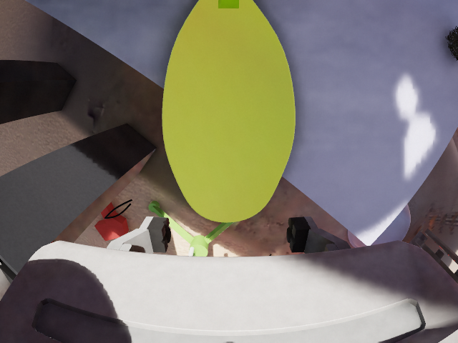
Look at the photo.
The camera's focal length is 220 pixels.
Approach-axis distance from fingertips to the spot at (26,169), please.
It's 131 millimetres.

To get the tool pointing straight at the loose green fan blade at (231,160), which way do I go and by how much?
That's 2 millimetres right and 37 millimetres up.

Is my hand nearer to the spot at (265,108) or to the spot at (69,180)?
The spot at (265,108) is nearest.

Please say if the spot at (26,169) is on the left or right of the tool.
From what I can see, left.

How far must I push the gripper forward so the fingertips line up with the loose green fan blade?
Roughly 25 millimetres.

